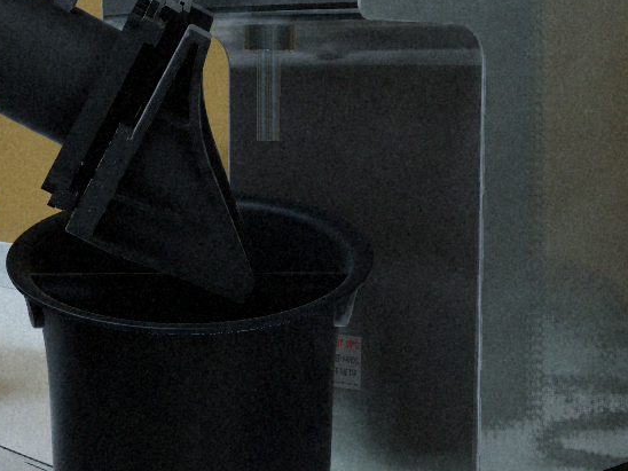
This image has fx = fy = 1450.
Which of the two, the point at (55, 370) or the point at (40, 212), is further from the camera?
Options: the point at (40, 212) | the point at (55, 370)
Answer: the point at (40, 212)
distance from the point at (552, 328) to the point at (595, 157)?
Options: 2in | 4in
Answer: 4in
How much distance separates the camera from the point at (439, 346)?
Options: 14in | 28in
Answer: 28in
Report the depth value at the point at (488, 288).
Options: 9in | 16in | 48in | 28in
Answer: 28in
Tell me the distance from the camera to the point at (595, 157).
Options: 30in | 18in | 7in | 11in
Answer: 30in
How far is the point at (457, 234) from me, looking through this camera?
Options: 28in | 72in | 17in | 45in
Answer: 28in
Find the real distance, not the image one, between the point at (55, 370) and the point at (457, 234).
Options: 8in | 15in
Answer: 8in
What's the camera depth reading for the point at (552, 328)?
Options: 18in | 30in | 11in
Answer: 30in
